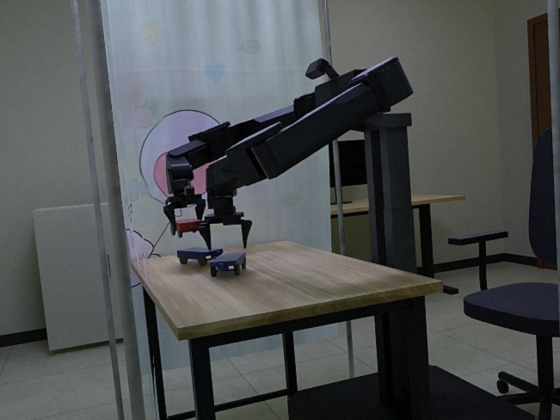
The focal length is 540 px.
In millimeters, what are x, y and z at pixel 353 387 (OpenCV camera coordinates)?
(258, 627, 1902)

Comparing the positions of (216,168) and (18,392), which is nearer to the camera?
(216,168)

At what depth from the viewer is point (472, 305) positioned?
1957 mm

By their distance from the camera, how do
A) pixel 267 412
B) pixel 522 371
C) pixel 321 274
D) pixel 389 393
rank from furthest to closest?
pixel 522 371, pixel 267 412, pixel 389 393, pixel 321 274

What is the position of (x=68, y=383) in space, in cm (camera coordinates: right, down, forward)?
(-111.2, 91.2, 285.5)

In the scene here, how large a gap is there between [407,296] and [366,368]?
5.358 ft

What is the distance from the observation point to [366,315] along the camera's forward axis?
1.200 metres

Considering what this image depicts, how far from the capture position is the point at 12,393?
277.7 centimetres

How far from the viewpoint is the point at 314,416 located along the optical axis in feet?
5.602

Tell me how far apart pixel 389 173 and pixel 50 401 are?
80.80 inches

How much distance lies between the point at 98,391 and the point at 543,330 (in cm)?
207.8

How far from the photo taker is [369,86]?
1.354 meters

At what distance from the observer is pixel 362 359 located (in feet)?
9.297

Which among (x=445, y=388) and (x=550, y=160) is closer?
(x=445, y=388)

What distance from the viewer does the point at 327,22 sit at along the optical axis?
2.247 metres

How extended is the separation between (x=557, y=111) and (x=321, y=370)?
187.9cm

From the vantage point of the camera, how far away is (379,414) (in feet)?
5.514
